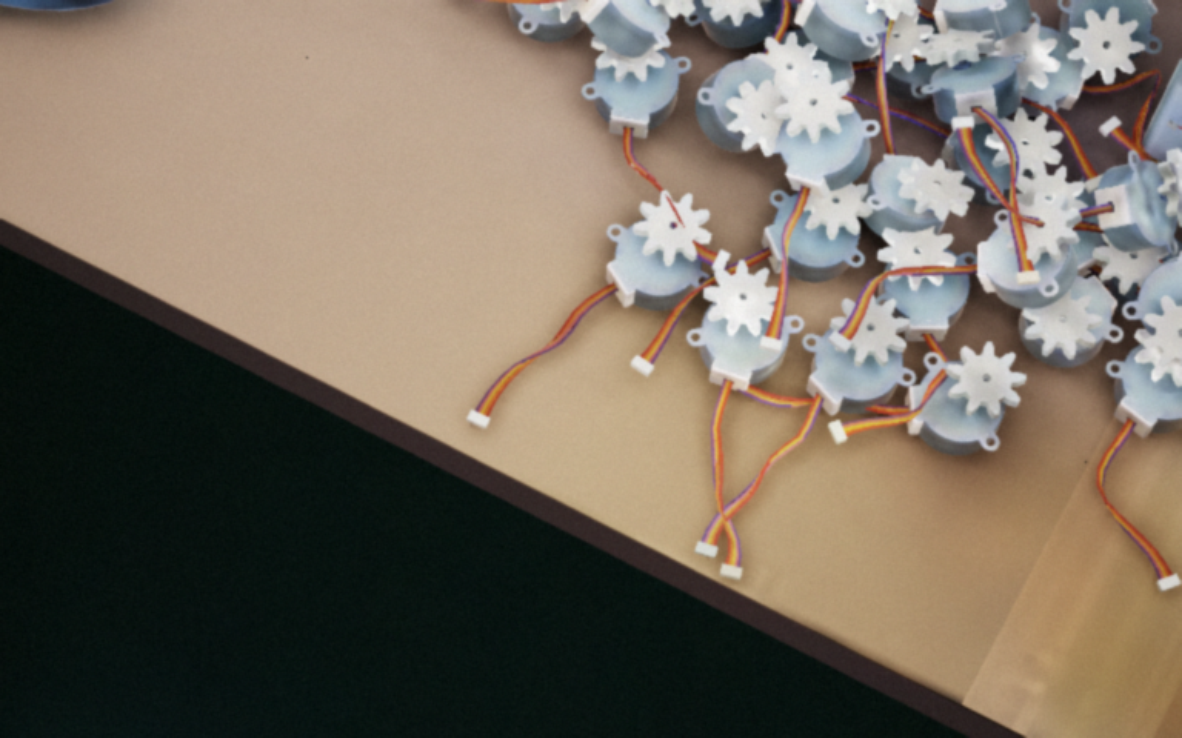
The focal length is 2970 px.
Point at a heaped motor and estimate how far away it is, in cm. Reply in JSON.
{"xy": [968, 80], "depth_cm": 127.0}
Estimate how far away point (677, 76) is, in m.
1.30
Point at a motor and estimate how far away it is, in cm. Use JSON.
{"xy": [978, 386], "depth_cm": 123.4}
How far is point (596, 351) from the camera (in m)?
1.26
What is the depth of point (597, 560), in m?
2.02
